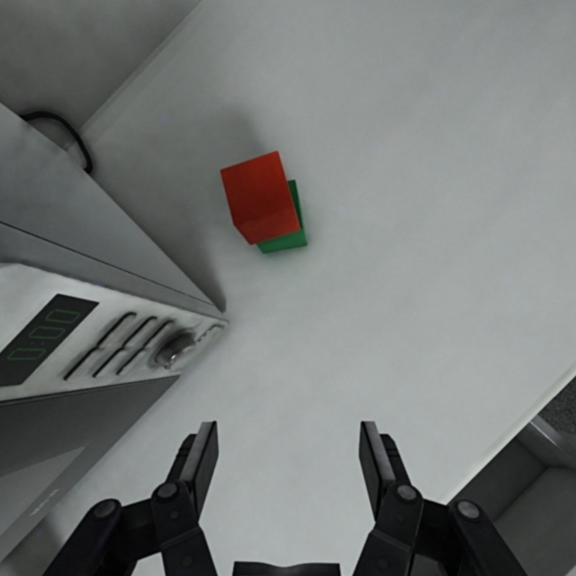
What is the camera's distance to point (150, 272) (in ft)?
0.78

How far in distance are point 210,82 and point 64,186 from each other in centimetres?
24.6

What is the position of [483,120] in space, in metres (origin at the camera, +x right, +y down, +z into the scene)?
(0.203, -0.170, 0.353)

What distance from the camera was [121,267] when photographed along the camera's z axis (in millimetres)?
192

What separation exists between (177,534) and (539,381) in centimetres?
33.5

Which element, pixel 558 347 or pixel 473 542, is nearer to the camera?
pixel 473 542

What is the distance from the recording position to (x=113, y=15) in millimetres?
374

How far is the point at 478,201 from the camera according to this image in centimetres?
33.6

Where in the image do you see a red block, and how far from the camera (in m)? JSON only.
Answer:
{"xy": [257, 178], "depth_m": 0.266}

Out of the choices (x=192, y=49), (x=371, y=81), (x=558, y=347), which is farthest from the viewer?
(x=192, y=49)

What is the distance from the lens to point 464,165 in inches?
13.63

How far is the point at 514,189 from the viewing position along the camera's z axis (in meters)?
0.33

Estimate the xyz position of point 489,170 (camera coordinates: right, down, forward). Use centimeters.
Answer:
(20.5, -11.7, 34.1)

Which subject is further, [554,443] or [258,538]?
[554,443]

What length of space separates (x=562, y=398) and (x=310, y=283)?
1204 millimetres

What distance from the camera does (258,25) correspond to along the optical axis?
0.42 metres

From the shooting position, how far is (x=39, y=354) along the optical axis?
0.487 feet

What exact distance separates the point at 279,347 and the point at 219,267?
11.0 centimetres
